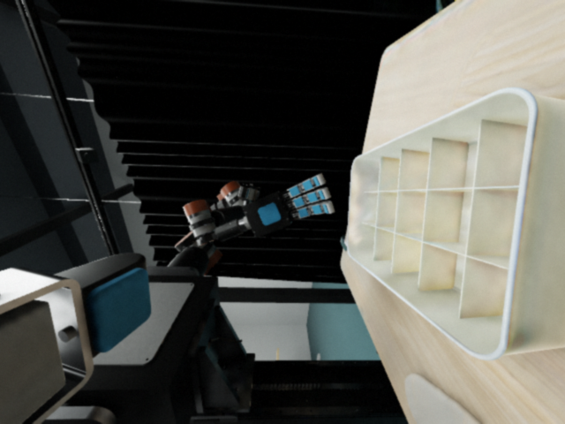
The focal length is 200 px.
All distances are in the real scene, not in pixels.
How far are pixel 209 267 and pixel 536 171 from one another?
947 millimetres

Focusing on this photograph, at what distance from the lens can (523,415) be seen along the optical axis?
7.16 inches

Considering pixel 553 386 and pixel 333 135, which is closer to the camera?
pixel 553 386

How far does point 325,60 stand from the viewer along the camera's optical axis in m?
1.213

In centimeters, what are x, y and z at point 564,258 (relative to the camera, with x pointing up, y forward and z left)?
(-3.1, 13.3, -18.9)

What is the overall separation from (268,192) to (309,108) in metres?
0.754

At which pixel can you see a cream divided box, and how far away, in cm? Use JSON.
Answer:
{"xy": [475, 226], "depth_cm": 18.6}

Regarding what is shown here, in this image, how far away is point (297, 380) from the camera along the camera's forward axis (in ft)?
2.039

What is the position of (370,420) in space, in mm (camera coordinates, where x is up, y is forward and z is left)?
(-550, 528, -233)

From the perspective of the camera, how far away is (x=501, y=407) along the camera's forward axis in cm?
19.9

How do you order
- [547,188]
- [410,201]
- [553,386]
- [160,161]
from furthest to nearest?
[160,161] > [410,201] > [553,386] > [547,188]

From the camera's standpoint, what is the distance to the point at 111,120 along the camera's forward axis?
144.1 cm

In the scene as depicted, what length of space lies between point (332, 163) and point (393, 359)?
151.7 centimetres

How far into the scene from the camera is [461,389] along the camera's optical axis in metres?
0.242

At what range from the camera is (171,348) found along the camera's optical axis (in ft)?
1.338

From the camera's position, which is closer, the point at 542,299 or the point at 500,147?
the point at 542,299

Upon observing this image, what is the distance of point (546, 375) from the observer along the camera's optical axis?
0.551 feet

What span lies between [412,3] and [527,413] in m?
1.734
